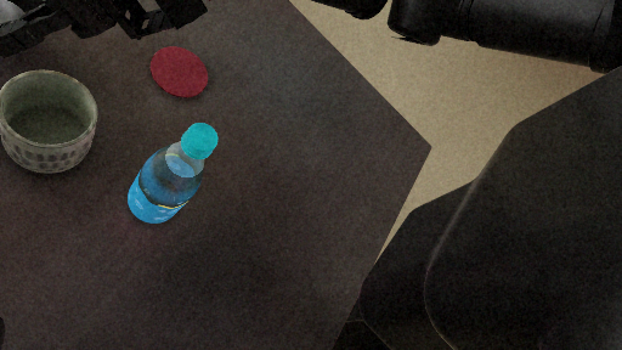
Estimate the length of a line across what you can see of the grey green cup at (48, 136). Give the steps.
Actual size ≈ 12.4 cm
Edge pixels: (48, 70), (48, 173)
Size in pixels = 173 - 70 = 103 px
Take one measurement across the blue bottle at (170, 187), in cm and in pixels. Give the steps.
Actual size ≈ 6.4 cm
Edge pixels: (141, 167), (188, 200)
Size in pixels = √((188 - 141)² + (200 - 167)²) = 57 px
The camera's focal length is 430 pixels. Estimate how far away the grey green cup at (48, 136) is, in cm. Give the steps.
Depth = focal length · actual size / size in pixels = 430 · 12.4 / 103 = 51.8 cm
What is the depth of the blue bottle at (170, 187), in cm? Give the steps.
Depth = focal length · actual size / size in pixels = 430 · 6.4 / 57 = 48.3 cm
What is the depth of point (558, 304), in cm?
21.7
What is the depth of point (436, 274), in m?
0.303
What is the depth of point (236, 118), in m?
0.712
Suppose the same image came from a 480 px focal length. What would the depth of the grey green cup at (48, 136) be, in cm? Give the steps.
Depth = focal length · actual size / size in pixels = 480 · 12.4 / 103 = 57.8 cm
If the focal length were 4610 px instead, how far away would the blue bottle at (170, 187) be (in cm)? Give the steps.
Depth = focal length · actual size / size in pixels = 4610 · 6.4 / 57 = 517.6 cm
